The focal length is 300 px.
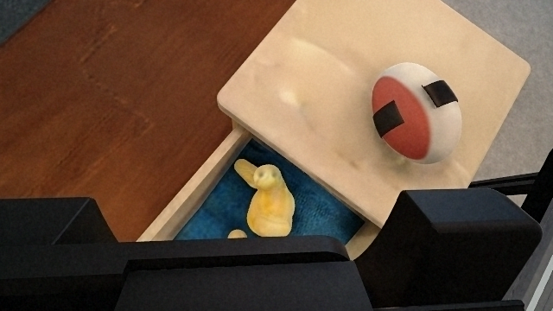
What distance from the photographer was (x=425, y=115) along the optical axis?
14.2 centimetres

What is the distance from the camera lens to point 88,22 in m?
0.277

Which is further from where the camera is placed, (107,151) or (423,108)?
(107,151)

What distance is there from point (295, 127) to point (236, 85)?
0.137ft

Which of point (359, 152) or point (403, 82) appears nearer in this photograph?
point (403, 82)

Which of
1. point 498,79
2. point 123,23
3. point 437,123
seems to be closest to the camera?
point 437,123

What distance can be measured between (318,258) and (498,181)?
50.6 centimetres

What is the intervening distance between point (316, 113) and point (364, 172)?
1.71 inches

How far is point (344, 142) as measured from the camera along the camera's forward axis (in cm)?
17.5

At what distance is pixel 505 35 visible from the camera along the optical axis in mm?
1140

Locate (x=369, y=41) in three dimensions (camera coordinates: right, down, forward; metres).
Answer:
(0.058, -0.072, 0.190)

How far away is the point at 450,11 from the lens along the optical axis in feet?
0.659

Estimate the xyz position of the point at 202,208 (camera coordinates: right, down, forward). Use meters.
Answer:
(-0.053, 0.038, 0.217)

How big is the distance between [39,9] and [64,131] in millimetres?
127

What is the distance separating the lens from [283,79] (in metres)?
0.178

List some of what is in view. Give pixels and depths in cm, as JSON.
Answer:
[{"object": "yellow duck toy", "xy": [263, 217], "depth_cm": 18.7}, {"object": "rounded toy", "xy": [421, 131], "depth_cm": 14.3}]

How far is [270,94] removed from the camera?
17.6cm

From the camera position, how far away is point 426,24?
0.197m
